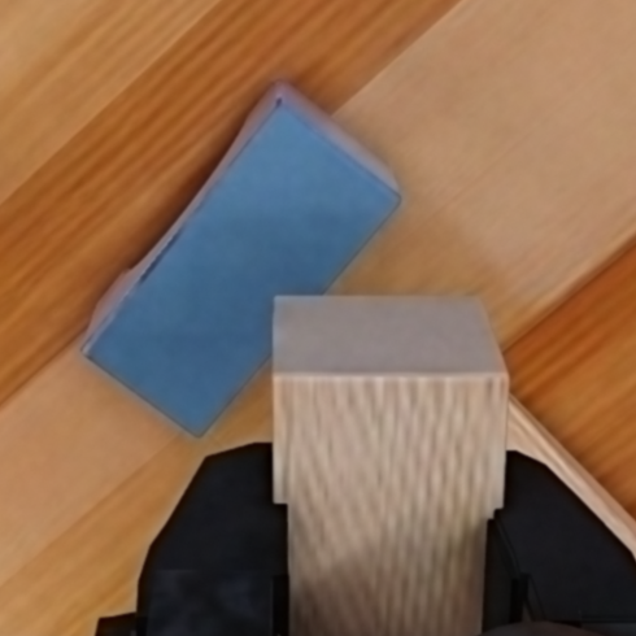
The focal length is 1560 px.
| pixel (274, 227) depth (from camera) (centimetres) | 28.5 |
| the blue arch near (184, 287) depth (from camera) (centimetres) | 28.8 |
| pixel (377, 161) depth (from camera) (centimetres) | 30.0 |
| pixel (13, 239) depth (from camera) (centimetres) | 31.5 |
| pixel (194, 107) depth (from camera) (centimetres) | 30.8 |
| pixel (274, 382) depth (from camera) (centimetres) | 18.6 |
